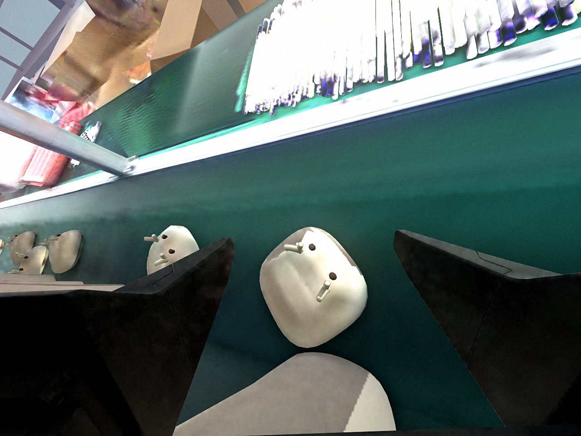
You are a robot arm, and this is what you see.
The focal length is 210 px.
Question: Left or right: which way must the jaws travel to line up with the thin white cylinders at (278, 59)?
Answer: left

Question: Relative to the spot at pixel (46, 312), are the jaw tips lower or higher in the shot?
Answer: higher

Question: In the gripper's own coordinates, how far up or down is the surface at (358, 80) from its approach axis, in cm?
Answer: up by 11.2cm

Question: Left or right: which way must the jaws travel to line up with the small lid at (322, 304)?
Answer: right

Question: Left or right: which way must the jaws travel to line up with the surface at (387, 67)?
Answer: right

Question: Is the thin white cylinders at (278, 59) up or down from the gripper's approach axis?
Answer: up

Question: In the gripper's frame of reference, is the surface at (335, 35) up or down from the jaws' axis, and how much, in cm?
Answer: up by 17.2cm

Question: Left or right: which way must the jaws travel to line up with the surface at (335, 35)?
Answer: right

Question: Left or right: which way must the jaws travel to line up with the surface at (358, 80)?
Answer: right

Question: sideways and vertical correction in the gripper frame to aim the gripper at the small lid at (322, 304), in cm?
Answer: right by 1.5cm / down by 7.8cm

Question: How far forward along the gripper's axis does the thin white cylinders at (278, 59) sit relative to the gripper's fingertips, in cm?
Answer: around 29.0cm

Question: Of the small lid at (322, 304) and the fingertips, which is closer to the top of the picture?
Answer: the fingertips

